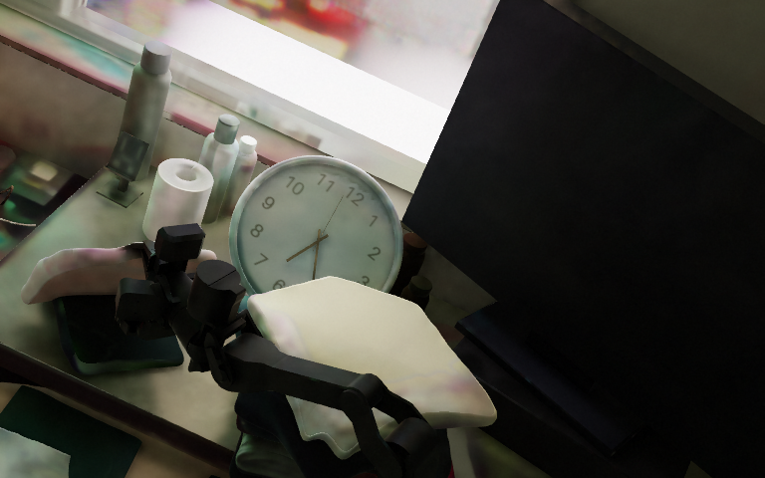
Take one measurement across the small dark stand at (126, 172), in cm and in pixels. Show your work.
Actual span ≈ 12.8 cm
Edge pixels: (113, 201), (142, 141)
Apparent span = √((142 − 113)² + (201 − 141)²) = 67 px
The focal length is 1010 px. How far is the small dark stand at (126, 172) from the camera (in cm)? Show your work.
Distance = focal length × actual span / apparent span = 1010 × 12.8 / 67 = 193.0 cm
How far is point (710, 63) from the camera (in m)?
1.618
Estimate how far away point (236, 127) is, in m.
1.794
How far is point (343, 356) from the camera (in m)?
1.370
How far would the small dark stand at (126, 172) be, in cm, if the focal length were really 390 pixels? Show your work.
Distance = focal length × actual span / apparent span = 390 × 12.8 / 67 = 74.5 cm
